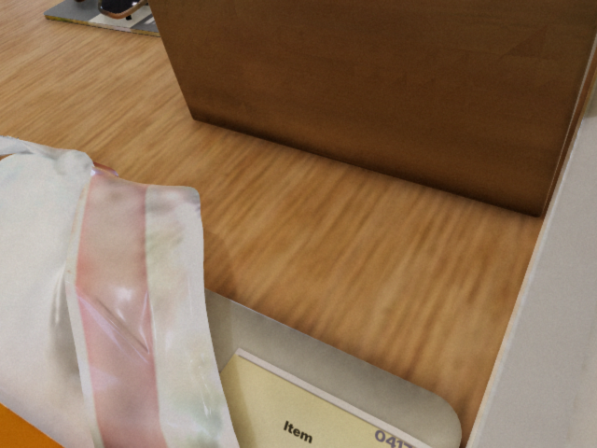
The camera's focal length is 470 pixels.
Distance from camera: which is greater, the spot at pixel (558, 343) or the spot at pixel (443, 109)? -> The spot at pixel (443, 109).
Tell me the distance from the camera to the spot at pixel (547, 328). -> 124 millimetres.
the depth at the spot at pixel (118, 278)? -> 168 millimetres.
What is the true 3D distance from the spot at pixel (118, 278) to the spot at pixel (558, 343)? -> 139 millimetres.
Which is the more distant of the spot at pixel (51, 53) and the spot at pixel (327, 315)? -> The spot at pixel (51, 53).
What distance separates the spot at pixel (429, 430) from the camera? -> 149 millimetres.
